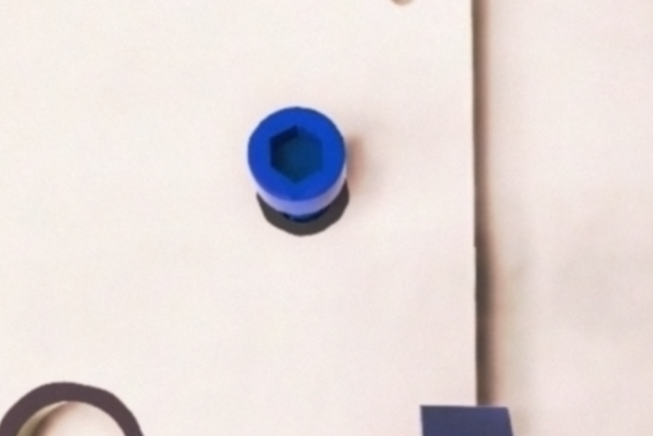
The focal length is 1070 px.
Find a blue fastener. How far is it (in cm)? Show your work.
Location: (278, 155)
Endpoints: (260, 122), (334, 197)
Span in pixels = sqrt((334 - 260)^2 + (197 - 122)^2) = 105 px
True span ≈ 1.3 cm
Distance = focal length * true span / span in pixels = 1070 * 1.3 / 105 = 13.2 cm
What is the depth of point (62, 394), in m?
0.149
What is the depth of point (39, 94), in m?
0.153
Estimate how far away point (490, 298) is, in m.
0.159
